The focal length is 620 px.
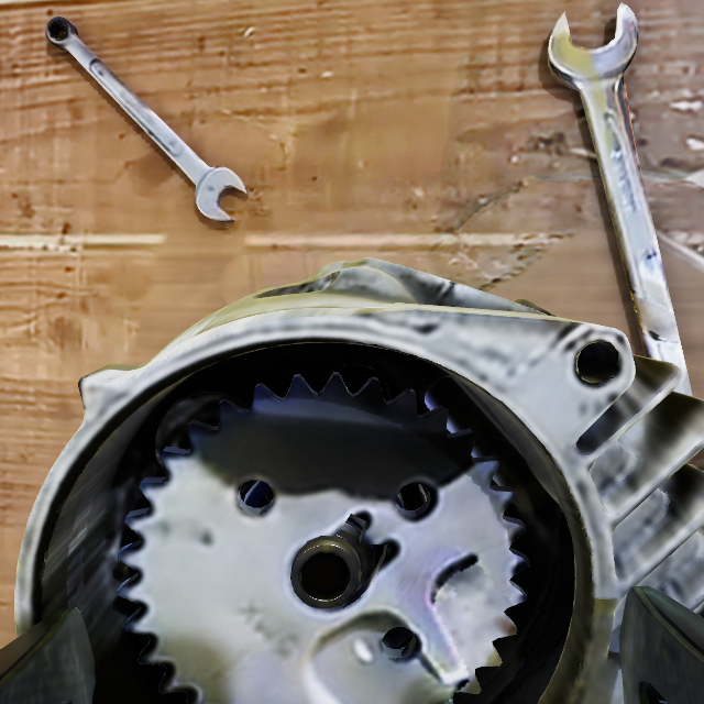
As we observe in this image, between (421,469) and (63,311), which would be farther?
(63,311)

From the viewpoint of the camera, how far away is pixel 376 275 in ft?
0.415

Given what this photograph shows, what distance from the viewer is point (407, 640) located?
0.417 ft

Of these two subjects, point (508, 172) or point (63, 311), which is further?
point (63, 311)

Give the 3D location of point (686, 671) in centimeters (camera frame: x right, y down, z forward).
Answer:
(3.9, 3.7, 7.3)

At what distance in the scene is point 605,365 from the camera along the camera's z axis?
0.320 ft

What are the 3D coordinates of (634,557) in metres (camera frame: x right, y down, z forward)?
(0.046, 0.033, 0.101)

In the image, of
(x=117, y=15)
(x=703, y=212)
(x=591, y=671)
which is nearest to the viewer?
(x=591, y=671)

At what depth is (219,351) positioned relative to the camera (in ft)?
0.295

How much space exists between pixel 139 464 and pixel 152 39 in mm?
195

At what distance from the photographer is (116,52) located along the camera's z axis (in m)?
0.248

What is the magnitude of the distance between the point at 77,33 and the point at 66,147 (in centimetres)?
4.5

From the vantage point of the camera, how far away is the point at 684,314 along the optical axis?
0.696 ft

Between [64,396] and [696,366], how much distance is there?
9.39 inches

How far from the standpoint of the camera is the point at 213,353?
0.295 ft

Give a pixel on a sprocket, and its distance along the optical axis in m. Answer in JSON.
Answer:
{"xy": [252, 609], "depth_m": 0.111}

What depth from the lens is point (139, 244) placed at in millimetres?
248

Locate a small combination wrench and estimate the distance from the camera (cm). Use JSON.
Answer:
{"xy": [178, 151], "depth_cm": 23.9}

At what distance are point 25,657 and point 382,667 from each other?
2.45 inches
